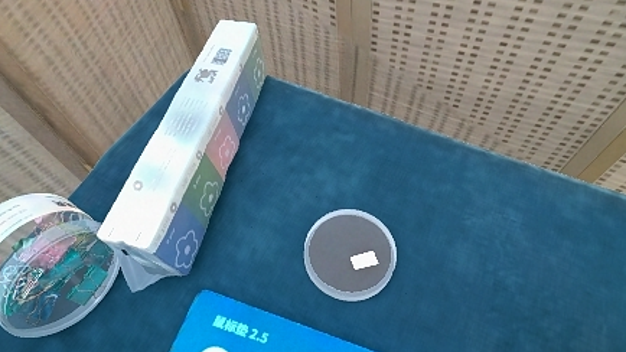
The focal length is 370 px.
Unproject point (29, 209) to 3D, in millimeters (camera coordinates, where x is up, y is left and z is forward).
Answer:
(-26, 218, 271)

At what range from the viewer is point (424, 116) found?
86.1cm

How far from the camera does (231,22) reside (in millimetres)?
412

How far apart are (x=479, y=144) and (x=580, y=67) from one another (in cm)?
25.9

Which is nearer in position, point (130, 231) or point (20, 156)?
point (130, 231)

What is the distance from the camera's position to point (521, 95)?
0.733 metres

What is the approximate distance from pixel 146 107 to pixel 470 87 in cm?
75.0

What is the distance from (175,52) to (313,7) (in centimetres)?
45.8

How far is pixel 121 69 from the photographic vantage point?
2.644 ft

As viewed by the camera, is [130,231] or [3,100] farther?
[3,100]

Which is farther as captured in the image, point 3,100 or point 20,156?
point 20,156

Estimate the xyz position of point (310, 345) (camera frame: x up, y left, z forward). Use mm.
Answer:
(-138, 3, 301)

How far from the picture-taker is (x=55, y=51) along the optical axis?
630mm

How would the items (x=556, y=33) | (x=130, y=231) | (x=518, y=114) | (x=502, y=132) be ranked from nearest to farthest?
(x=130, y=231) < (x=556, y=33) < (x=518, y=114) < (x=502, y=132)

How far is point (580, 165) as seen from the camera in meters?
0.813

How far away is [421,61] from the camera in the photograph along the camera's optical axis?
743 millimetres

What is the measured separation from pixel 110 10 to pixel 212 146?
1.958 feet

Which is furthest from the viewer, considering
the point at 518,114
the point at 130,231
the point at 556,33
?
the point at 518,114

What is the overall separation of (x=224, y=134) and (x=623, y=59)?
0.645 meters

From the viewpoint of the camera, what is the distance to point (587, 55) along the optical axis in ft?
2.070

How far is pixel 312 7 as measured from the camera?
749mm

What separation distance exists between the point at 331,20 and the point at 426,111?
0.291 m

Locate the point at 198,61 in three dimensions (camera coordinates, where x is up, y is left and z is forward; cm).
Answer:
(11.9, 12.0, 37.8)
